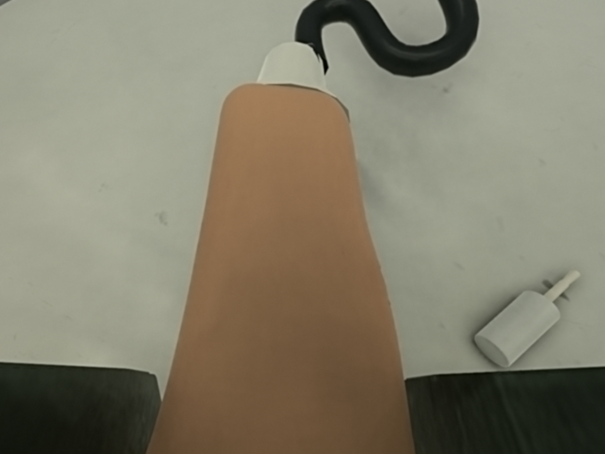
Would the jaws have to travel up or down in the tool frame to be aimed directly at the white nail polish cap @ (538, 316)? Move the gripper down.
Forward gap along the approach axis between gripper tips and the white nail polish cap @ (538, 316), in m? Around 0.060 m forward.
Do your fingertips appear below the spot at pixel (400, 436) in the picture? No.
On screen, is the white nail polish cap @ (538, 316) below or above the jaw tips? The white nail polish cap @ (538, 316) appears above the jaw tips in the picture.
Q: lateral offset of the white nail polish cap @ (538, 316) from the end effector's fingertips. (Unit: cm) Maybe 10.7 cm right.
